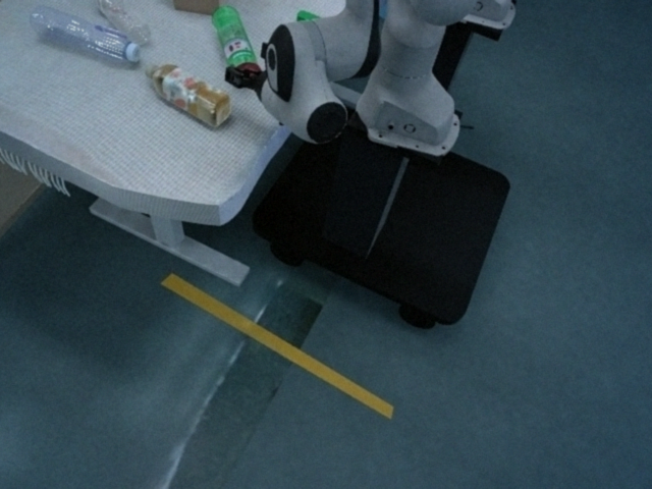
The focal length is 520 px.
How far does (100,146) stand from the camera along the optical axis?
98.2 cm

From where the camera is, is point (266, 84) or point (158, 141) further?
point (158, 141)

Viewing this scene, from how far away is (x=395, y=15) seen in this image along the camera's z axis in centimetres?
90.0

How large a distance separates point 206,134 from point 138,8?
17.12 inches

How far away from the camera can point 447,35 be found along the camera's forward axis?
4.534ft

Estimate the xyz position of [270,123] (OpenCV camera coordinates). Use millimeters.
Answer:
(-115, -251, 1067)

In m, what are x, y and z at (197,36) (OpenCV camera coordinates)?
(-0.297, -0.481, 1.186)

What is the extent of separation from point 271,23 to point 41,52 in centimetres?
51.4

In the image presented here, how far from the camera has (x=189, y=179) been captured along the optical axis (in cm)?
96.5

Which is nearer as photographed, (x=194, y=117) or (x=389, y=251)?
(x=194, y=117)

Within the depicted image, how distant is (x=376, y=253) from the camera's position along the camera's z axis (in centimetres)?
161.1

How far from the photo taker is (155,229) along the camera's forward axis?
1628 mm

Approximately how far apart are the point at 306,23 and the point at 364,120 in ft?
1.092

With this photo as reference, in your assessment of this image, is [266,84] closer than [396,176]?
Yes

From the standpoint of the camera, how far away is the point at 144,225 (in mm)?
1700

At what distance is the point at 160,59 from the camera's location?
1.130 metres

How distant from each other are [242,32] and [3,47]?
0.507 meters
